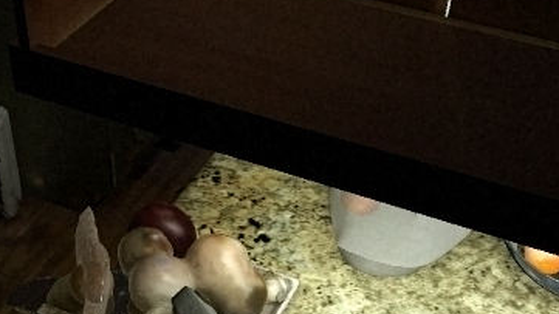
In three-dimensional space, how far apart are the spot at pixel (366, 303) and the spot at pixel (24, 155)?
Estimated: 1.75 metres.
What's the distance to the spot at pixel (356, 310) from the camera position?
Around 1.38 metres.
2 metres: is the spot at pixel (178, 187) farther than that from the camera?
yes
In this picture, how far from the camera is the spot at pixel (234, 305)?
It's roughly 1.21 metres from the lens.
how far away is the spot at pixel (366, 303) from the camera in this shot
I'd say 1.39 metres.
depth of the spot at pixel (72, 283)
It's about 1.20 metres away.
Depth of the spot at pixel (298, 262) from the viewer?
The depth is 1.46 metres.
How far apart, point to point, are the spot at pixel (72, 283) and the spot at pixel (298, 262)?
It comes to 0.41 metres.
